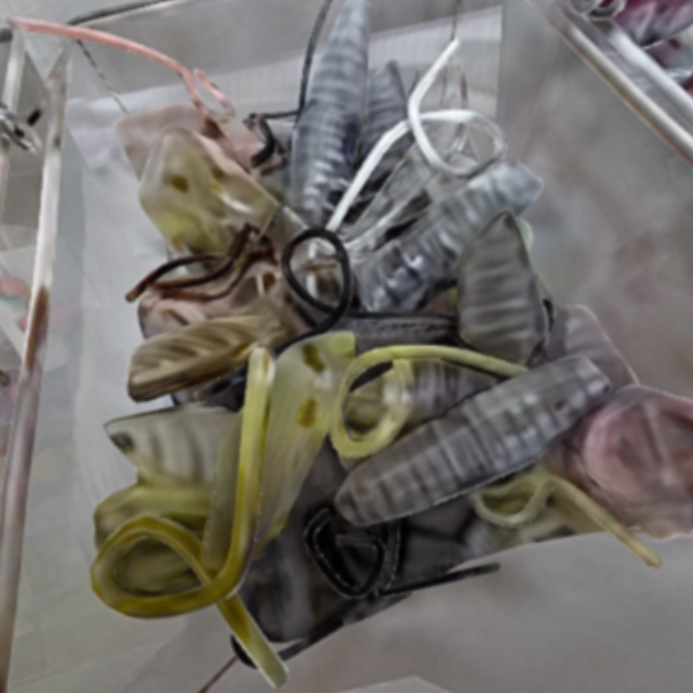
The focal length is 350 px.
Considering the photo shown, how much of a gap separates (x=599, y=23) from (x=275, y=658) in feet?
0.971

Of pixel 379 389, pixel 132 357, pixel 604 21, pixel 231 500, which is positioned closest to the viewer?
pixel 231 500

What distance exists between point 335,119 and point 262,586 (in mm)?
241

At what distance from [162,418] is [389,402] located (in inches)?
3.37

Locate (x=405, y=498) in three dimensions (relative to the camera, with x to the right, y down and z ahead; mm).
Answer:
(24, 64, 126)

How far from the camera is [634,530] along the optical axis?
0.523ft

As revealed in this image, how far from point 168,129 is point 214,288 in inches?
2.86

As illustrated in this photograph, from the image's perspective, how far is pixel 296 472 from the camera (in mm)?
106

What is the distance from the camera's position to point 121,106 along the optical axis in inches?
10.47

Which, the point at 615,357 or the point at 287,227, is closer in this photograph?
the point at 615,357

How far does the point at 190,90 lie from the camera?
21.1 centimetres

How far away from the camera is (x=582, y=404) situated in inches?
5.21

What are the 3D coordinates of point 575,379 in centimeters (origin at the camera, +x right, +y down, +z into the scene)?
(9.1, 1.8, 13.5)

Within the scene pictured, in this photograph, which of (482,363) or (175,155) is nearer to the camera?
(482,363)

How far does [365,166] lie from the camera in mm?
195

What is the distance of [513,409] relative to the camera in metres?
0.137

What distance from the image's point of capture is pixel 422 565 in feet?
0.447

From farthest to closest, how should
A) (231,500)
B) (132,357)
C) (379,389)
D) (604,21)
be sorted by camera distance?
(604,21) > (379,389) > (132,357) > (231,500)

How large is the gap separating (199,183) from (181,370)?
11.6cm

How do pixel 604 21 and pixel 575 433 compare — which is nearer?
pixel 575 433

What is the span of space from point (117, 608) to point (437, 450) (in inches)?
4.64

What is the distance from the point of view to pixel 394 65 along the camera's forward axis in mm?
248

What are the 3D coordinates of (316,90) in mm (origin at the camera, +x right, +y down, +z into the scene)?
(-15, -132, 233)
